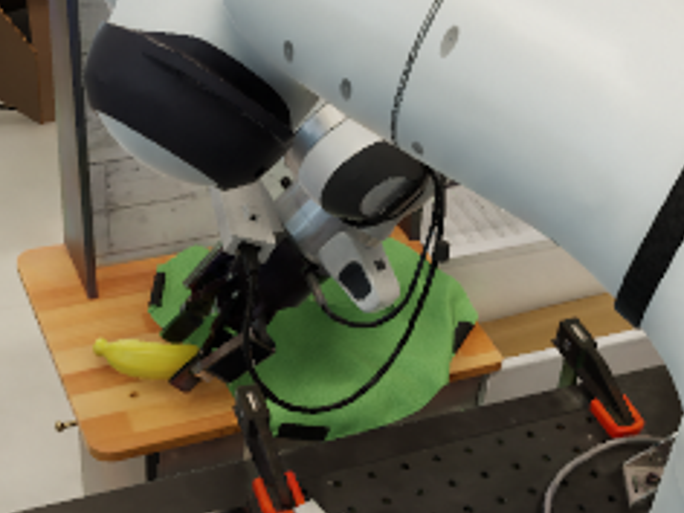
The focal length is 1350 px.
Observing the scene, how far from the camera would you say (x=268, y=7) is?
550 millimetres

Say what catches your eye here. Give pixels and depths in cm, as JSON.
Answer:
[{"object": "yellow banana", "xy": [140, 360], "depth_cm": 121.2}]

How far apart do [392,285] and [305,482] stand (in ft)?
0.924

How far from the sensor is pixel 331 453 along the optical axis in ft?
3.163

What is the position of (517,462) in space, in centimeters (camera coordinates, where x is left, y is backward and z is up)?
(-12.5, -95.3, -14.7)

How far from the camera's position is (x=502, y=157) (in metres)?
0.518

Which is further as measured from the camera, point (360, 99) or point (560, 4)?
point (360, 99)

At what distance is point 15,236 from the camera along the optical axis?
230.8cm

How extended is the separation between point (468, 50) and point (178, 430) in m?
0.736

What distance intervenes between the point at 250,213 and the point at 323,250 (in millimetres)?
77

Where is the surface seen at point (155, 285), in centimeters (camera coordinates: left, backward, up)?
(17.8, -132.0, -2.9)

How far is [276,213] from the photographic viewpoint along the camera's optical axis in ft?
3.775

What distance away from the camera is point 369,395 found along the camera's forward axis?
123.6 cm

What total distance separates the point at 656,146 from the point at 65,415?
63.49 inches

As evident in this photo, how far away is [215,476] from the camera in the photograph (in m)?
0.939

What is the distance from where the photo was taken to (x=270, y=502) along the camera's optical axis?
894 mm
